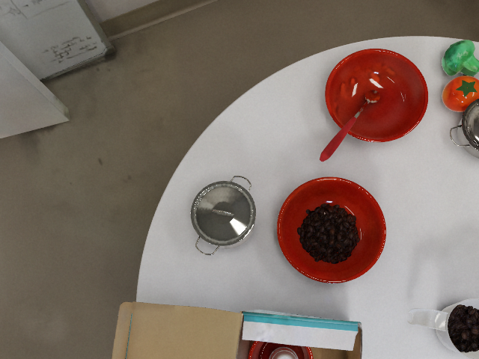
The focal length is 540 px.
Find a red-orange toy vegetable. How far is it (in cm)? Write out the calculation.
Location: (451, 97)
Endpoints: (460, 76), (460, 112)
Size in pixels = 112 − 76 = 36 px
True size ≈ 5.8 cm
Depth = focal length × true size ÷ size in pixels = 540 × 5.8 ÷ 36 = 87.0 cm
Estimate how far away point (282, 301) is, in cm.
84.7
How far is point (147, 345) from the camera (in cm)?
69.4
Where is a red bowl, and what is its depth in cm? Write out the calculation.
Location: (371, 221)
Endpoints: (276, 229), (386, 229)
Size in pixels = 386 − 276 = 110 px
True size ≈ 16.2 cm
Depth = focal length × true size ÷ size in pixels = 540 × 16.2 ÷ 110 = 79.5 cm
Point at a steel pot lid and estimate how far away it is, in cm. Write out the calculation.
Location: (212, 221)
Endpoints: (223, 180), (223, 246)
Size in pixels = 246 − 180 = 66 px
True size ≈ 10.0 cm
Depth = focal length × true size ÷ size in pixels = 540 × 10.0 ÷ 66 = 81.8 cm
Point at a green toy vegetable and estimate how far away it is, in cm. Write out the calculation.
Location: (456, 62)
Endpoints: (460, 41), (460, 72)
Size in pixels = 72 − 41 = 31 px
True size ≈ 5.1 cm
Depth = focal length × true size ÷ size in pixels = 540 × 5.1 ÷ 31 = 88.8 cm
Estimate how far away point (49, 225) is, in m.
1.673
